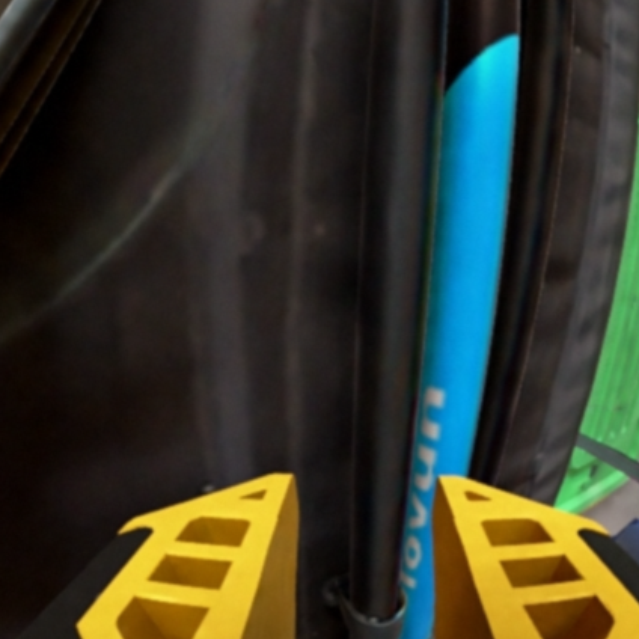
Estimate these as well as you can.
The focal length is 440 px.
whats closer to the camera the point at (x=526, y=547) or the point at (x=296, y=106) the point at (x=526, y=547)
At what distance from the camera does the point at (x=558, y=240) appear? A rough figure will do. 5 in
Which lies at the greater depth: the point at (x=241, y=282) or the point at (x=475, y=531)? the point at (x=241, y=282)
